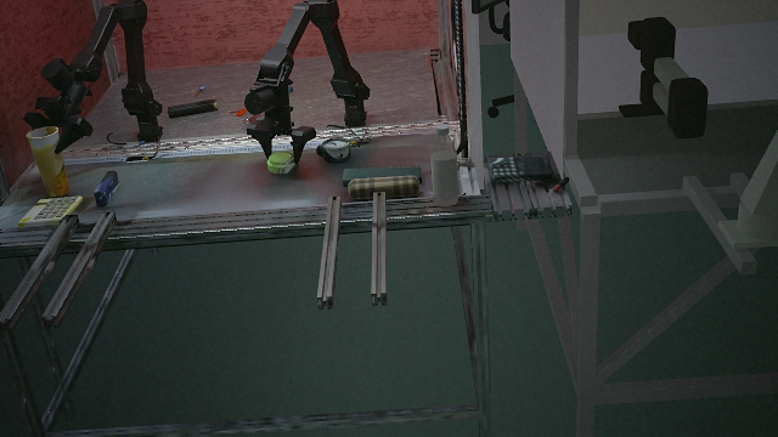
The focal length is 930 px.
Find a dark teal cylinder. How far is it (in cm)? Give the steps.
Position in the image: (338, 146)
Edge pixels: (316, 150), (351, 150)
Apparent size = 351 - 316 = 35 px
Actual size ≈ 9.8 cm
Distance from the camera = focal length · actual size / apparent size = 930 · 9.8 / 35 = 260.4 cm
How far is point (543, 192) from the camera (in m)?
2.228
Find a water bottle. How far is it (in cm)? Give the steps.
Position in the image: (449, 189)
Edge pixels: (441, 124), (446, 206)
Apparent size = √((446 - 441)² + (206 - 124)²) = 82 px
Actual size ≈ 19.8 cm
Distance from the camera = focal length · actual size / apparent size = 930 · 19.8 / 82 = 224.6 cm
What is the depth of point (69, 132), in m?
2.369
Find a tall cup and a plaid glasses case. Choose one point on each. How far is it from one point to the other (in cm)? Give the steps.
Tall cup: pixel (52, 170), depth ≈ 236.4 cm
Plaid glasses case: pixel (399, 187), depth ≈ 223.4 cm
Offset across the image ≈ 88.5 cm
Depth offset = 236.4 - 223.4 = 13.0 cm
Distance = √(offset across the image² + depth offset²) = √(88.5² + 13.0²) = 89.4 cm
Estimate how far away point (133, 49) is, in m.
2.608
